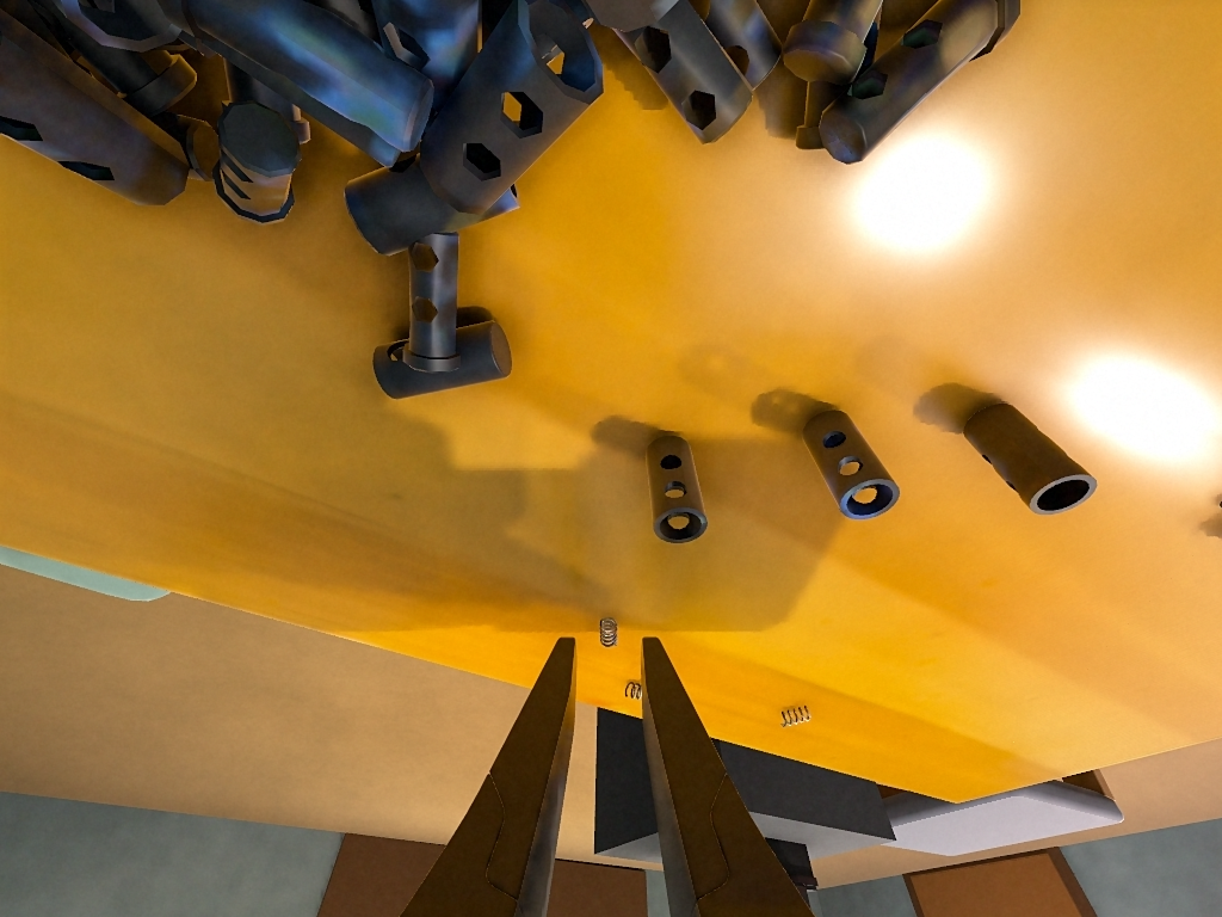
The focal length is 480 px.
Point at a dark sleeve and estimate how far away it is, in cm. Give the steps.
Pixel: (676, 463)
Edge pixels: (670, 436), (682, 543)
Size in pixels = √((682 - 670)² + (543 - 436)²) = 108 px
True size ≈ 1.9 cm
Distance from the camera = focal length · true size / size in pixels = 480 · 1.9 / 108 = 8.4 cm
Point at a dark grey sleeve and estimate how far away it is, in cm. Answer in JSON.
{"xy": [494, 357], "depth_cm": 6.7}
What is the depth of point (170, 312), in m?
0.071
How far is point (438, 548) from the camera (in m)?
0.108
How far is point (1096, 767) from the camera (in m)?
0.204
